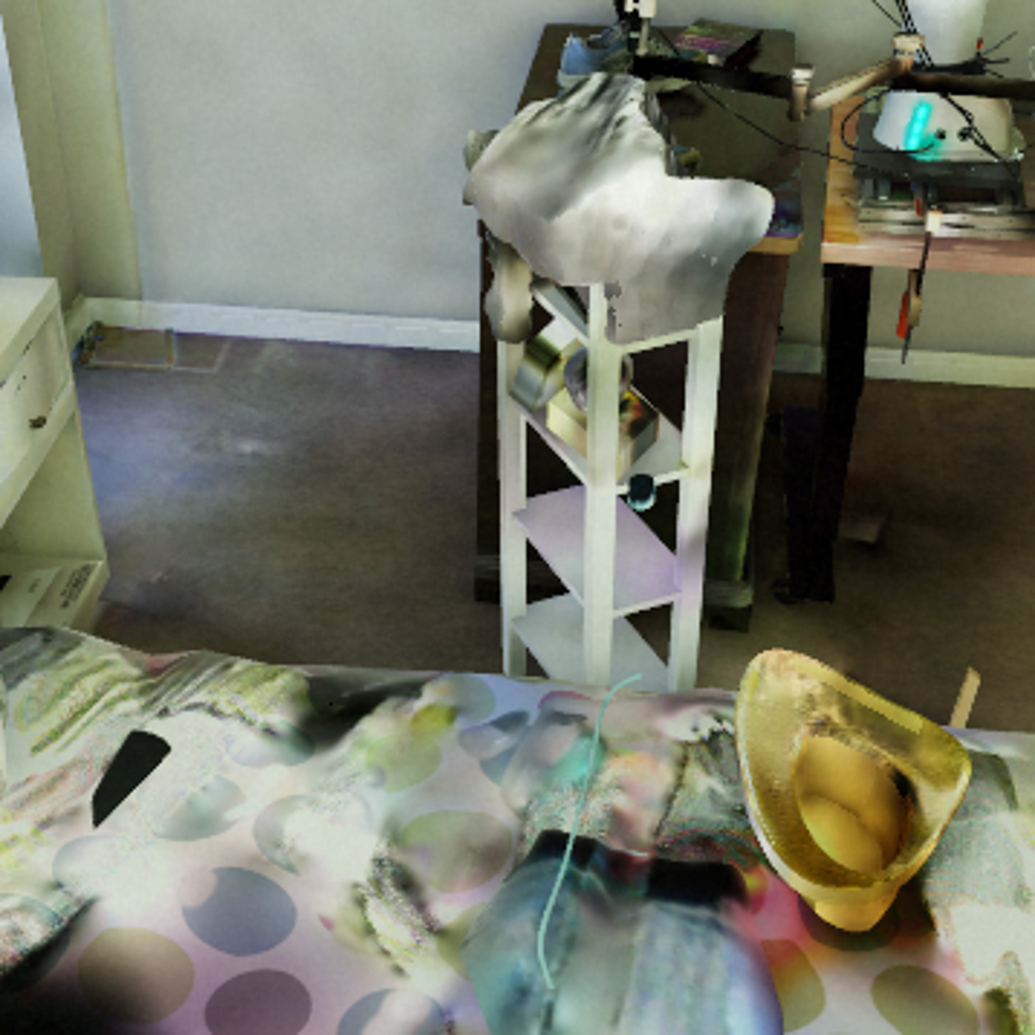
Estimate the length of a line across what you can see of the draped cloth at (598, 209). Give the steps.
Real size ≈ 33.5 cm
Edges: (485, 234), (745, 179)
Size in the image = √((745 − 485)² + (234 − 179)²) = 266 px
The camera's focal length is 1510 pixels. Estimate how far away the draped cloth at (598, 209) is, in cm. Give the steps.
Depth = focal length × real size / size in the image = 1510 × 33.5 / 266 = 190.2 cm
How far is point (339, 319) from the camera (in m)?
3.59
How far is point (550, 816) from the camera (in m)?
1.87
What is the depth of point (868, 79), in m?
2.03
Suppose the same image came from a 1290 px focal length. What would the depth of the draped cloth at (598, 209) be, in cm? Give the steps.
Depth = focal length × real size / size in the image = 1290 × 33.5 / 266 = 162.5 cm
